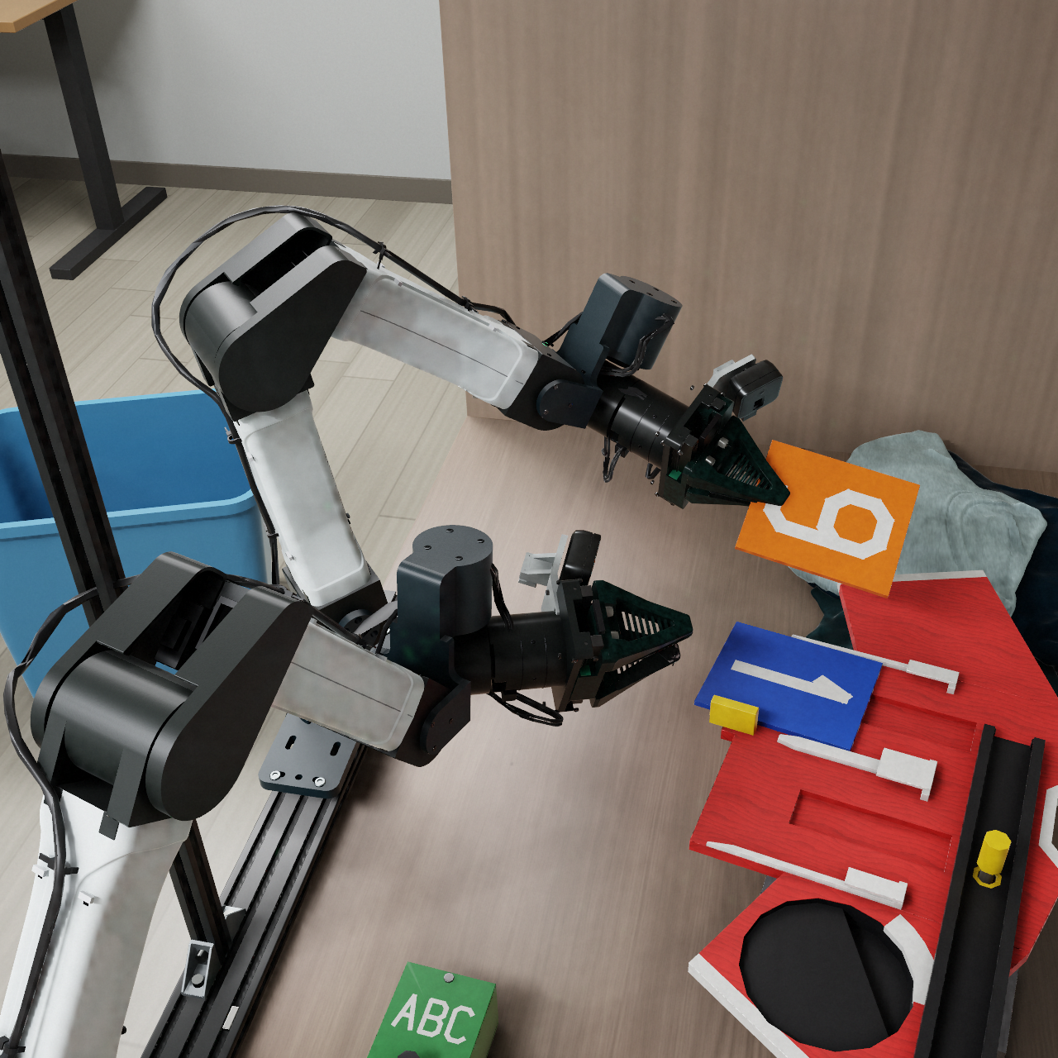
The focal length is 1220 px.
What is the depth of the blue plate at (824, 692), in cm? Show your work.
Real size ≈ 12.4 cm
Opposite edges: (714, 664), (866, 707)
Apparent size = √((866 - 714)² + (707 - 664)²) = 158 px
Depth = focal length × real size / apparent size = 1220 × 12.4 / 158 = 95.7 cm
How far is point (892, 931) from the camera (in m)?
0.80
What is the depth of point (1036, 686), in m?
0.97
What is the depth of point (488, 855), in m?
1.00
